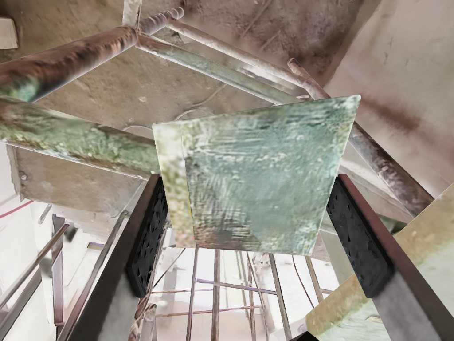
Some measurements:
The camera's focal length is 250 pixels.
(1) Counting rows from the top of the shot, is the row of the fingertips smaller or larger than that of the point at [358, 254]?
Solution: smaller
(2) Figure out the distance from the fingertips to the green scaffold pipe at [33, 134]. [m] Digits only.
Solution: 0.193
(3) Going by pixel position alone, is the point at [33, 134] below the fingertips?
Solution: no
